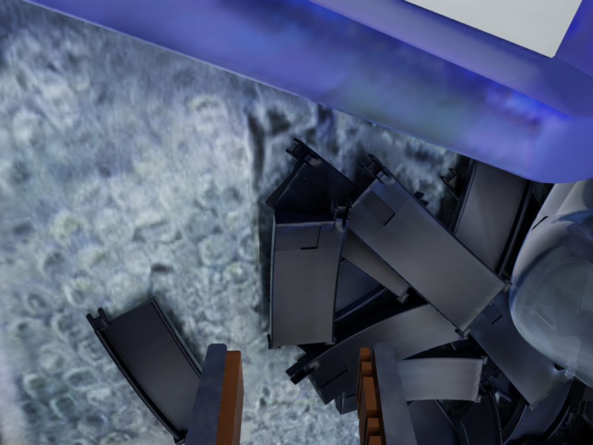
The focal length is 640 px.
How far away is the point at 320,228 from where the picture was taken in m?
0.168

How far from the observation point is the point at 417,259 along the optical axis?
0.606ft

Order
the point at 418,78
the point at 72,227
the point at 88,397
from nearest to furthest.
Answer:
the point at 418,78, the point at 72,227, the point at 88,397

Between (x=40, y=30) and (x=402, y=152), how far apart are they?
0.338ft

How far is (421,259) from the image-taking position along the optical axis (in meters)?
0.185

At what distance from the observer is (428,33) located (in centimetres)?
15.3

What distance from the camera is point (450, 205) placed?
205mm

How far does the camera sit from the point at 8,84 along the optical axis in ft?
0.496

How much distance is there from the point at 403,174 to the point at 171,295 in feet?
0.257

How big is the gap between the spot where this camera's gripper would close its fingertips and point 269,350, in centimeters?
6.9

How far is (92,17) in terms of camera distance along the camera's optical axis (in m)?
0.118

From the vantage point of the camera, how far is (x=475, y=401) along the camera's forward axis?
231 millimetres

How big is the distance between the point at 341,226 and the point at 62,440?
0.371 ft

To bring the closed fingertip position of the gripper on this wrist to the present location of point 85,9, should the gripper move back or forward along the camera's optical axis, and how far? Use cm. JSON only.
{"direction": "back", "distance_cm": 2.5}

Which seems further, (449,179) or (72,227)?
(449,179)

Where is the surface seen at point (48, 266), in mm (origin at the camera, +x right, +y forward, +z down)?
(-67, 174, 12)

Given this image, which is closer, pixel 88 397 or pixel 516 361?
pixel 88 397

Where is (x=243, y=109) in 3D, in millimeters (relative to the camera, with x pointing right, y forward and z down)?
(-14, 171, -30)

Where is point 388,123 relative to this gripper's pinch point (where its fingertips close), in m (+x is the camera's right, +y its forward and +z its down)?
(0.020, 0.006, -0.055)

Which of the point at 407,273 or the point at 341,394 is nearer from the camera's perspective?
the point at 407,273

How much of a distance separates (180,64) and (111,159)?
0.031m

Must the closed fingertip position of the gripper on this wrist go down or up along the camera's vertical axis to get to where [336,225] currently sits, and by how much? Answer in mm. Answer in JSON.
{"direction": "up", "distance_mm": 32}

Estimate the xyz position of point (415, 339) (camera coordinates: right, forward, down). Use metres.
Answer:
(0.038, 0.206, 0.038)

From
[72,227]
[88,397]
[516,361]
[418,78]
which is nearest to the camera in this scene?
[418,78]

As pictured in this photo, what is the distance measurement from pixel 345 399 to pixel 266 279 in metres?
0.057

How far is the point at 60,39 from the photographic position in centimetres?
15.0

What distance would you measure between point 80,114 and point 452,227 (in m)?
0.110
